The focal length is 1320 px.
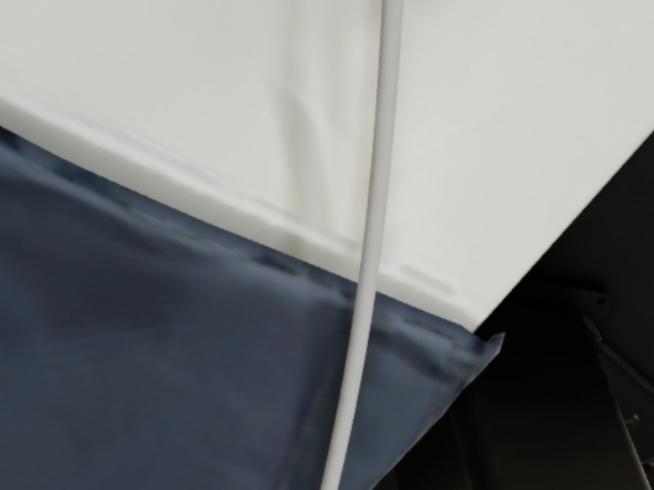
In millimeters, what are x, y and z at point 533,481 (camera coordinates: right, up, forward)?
(141, -162, 894)

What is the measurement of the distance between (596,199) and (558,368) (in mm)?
141

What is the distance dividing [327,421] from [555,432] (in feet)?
1.934

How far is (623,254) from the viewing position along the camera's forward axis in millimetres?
1079

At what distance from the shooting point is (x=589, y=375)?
1014 millimetres

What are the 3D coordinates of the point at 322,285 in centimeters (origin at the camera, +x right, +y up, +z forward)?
(-0.1, -1.1, 35.4)

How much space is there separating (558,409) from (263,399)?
62.6 cm

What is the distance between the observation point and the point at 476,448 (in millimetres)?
912

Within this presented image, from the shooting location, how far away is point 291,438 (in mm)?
388

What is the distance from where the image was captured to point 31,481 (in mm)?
387

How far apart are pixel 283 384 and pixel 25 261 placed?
81 millimetres

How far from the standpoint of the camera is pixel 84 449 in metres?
0.382

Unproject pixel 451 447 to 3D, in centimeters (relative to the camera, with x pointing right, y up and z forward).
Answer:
(8.9, -14.6, 94.5)

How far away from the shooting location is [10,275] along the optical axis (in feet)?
1.123

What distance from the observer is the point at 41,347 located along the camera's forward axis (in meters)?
0.358

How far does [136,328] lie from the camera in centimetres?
35.6
